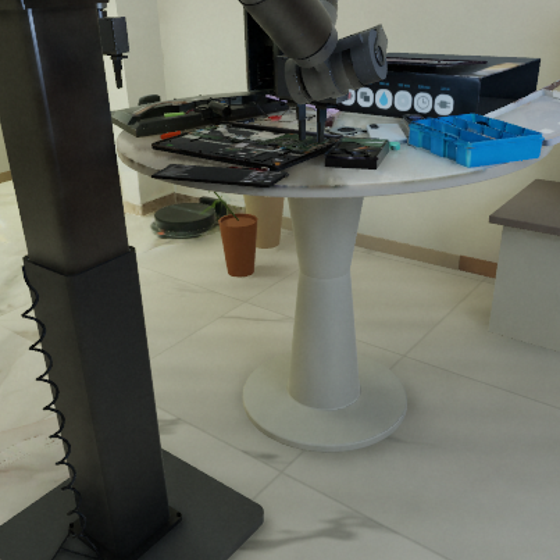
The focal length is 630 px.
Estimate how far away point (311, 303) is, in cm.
173.0
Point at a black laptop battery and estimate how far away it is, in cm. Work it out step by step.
Location: (188, 174)
Edge pixels: (155, 173), (283, 177)
Apparent size = sqrt((283 - 155)**2 + (177 - 173)**2) = 128 px
True size ~ 25.0 cm
Distance = focal length * true size / apparent size = 630 * 25.0 / 128 = 123.0 cm
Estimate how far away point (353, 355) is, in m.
1.817
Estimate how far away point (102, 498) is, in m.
1.338
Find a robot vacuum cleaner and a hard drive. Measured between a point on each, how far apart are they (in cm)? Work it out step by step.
Robot vacuum cleaner: pixel (202, 218), depth ~ 323.9 cm
Hard drive: pixel (367, 154), depth ~ 119.6 cm
Offset in the image plane ~ 43.2 cm
Depth offset = 323.9 - 119.6 = 204.3 cm
Total distance = sqrt(offset in the image plane**2 + depth offset**2) = sqrt(43.2**2 + 204.3**2) = 208.8 cm
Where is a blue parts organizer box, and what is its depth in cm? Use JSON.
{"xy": [525, 132], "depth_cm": 122.2}
